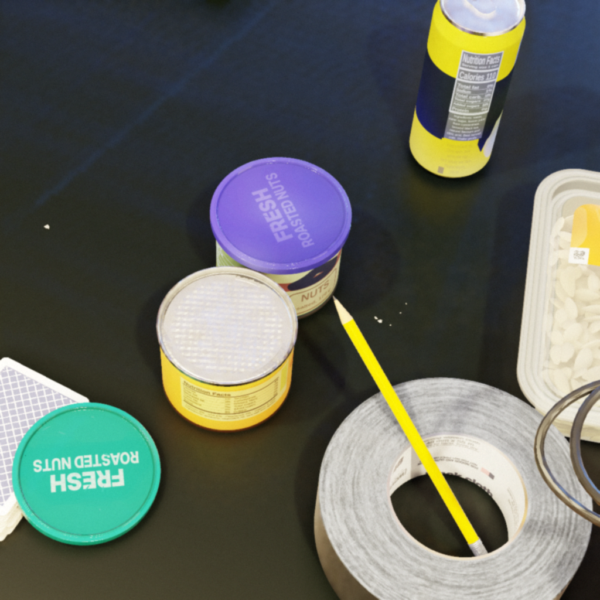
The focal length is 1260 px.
* **z offset the drink can at (469, 122) from the yellow pencil at (466, 527):** 118 millimetres
* **the green lid at (62, 488) distance to camera:** 740 millimetres
* **range the yellow pencil at (466, 527) to the green lid at (62, 488):** 236 millimetres
